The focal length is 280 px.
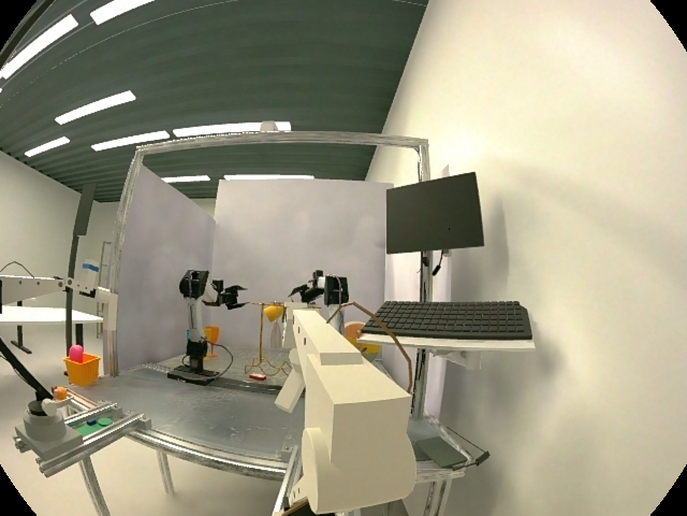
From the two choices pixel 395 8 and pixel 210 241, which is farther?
pixel 210 241

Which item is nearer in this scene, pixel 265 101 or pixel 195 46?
pixel 195 46

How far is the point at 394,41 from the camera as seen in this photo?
4.471 ft

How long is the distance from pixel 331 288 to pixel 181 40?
1.962m

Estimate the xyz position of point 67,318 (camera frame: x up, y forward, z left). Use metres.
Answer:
(-0.226, 0.640, 1.030)

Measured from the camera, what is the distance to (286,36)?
52.67 inches

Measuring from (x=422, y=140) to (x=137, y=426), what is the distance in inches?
48.04

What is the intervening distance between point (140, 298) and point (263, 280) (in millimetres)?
903

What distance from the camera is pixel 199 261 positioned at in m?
1.597

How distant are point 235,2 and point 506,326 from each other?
6.589ft

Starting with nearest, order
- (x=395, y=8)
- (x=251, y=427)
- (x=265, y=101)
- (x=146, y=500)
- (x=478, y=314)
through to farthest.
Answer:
(x=478, y=314) < (x=251, y=427) < (x=146, y=500) < (x=395, y=8) < (x=265, y=101)

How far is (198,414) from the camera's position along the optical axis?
65.5 cm

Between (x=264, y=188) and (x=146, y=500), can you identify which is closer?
(x=146, y=500)

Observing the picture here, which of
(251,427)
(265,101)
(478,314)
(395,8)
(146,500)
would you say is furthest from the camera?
(265,101)

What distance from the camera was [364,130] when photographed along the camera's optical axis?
2524 millimetres

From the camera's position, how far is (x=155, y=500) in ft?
2.498

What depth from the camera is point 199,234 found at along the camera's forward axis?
5.167ft

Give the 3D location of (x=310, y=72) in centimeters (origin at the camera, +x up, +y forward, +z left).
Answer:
(137.6, 172.4, 24.3)

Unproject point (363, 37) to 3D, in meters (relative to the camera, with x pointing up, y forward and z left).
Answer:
(1.394, 1.352, -0.125)

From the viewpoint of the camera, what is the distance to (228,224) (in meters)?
1.880

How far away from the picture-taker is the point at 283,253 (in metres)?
1.844

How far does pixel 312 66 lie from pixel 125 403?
7.234ft

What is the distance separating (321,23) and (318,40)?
0.126 m
